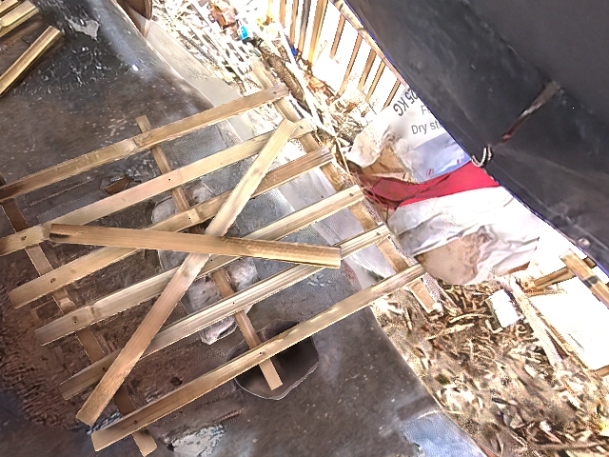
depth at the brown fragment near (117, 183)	78.2 cm.
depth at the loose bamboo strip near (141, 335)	58.9 cm.
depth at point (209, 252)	63.5 cm.
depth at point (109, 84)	85.6 cm.
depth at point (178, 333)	60.4 cm.
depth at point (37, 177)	65.6 cm.
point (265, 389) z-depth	63.8 cm.
